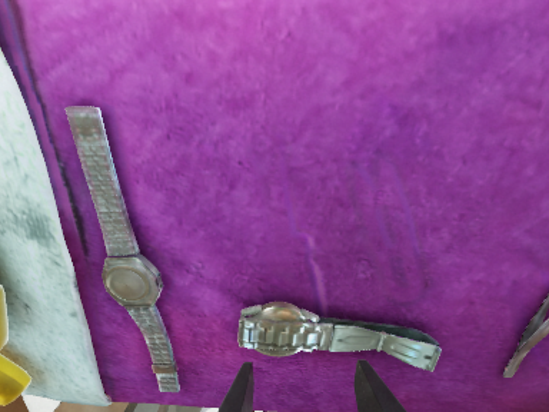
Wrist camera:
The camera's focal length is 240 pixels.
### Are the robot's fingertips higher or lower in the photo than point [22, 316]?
The robot's fingertips are lower in the photo.

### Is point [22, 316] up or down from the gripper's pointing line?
In the gripper's own frame, the vertical direction toward point [22, 316] is down.

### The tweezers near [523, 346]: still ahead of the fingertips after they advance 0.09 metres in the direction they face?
No

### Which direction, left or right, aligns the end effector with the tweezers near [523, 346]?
Right, judging by the image.

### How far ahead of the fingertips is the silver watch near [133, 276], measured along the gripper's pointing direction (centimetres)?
5.6 centimetres more.

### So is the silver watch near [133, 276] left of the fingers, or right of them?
Left!

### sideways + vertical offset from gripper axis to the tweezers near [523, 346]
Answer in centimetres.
You'd move 15.4 centimetres to the right and 5.9 centimetres down.

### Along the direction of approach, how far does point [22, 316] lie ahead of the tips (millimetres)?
It's 63 millimetres.

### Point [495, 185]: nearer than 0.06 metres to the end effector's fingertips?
No

